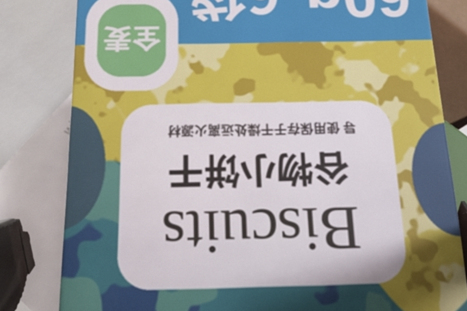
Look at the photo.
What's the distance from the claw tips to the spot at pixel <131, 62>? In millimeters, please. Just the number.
44

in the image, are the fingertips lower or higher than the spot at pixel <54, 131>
lower

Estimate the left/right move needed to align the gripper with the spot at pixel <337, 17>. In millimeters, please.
right: 19

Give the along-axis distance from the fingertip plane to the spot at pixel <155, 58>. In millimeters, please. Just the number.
8

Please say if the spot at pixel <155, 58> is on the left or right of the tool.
left

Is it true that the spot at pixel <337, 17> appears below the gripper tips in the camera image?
no

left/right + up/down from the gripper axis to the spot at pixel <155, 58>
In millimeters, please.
left: 18; up: 38

